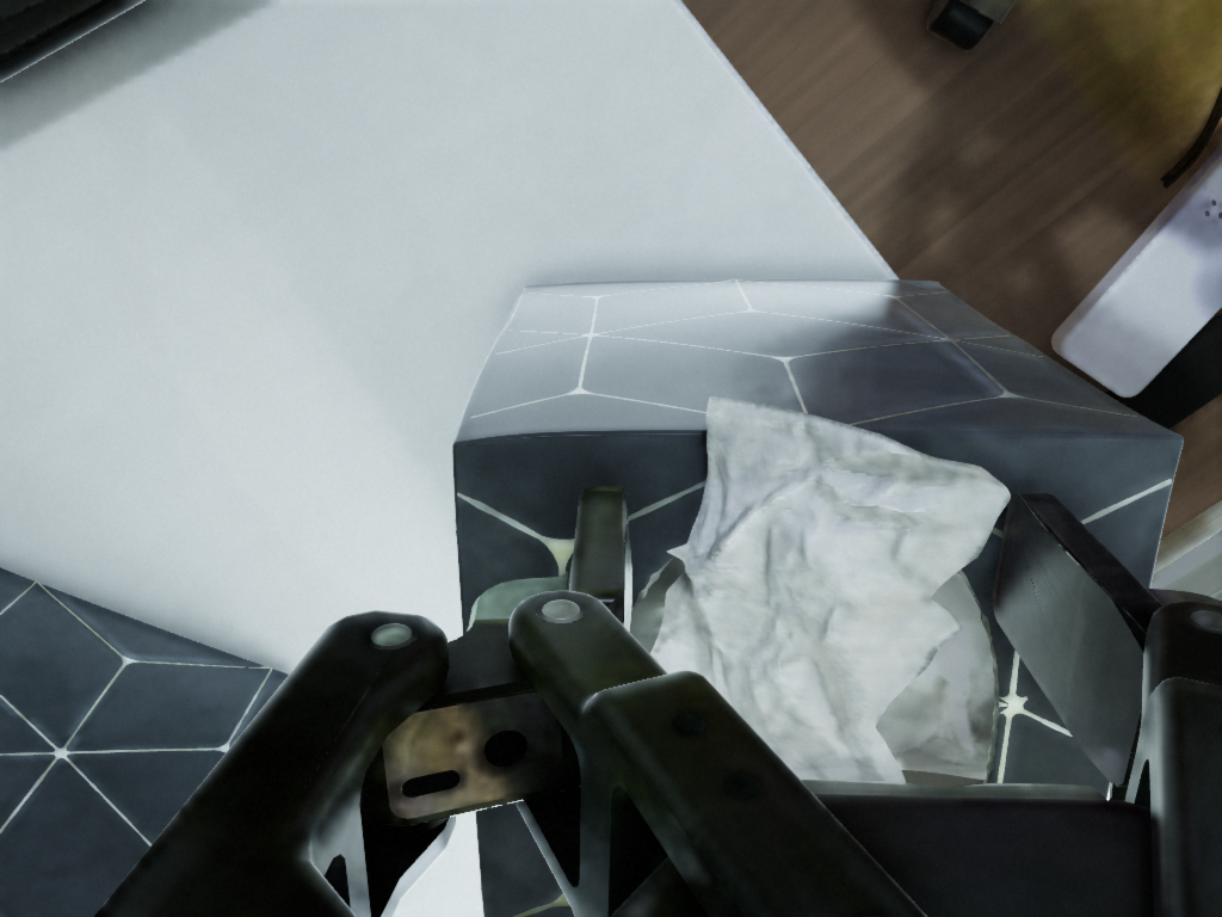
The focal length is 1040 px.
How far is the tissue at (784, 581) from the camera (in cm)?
15.4
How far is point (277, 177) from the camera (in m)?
0.274
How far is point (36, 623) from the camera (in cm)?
30.1
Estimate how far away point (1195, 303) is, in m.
0.999
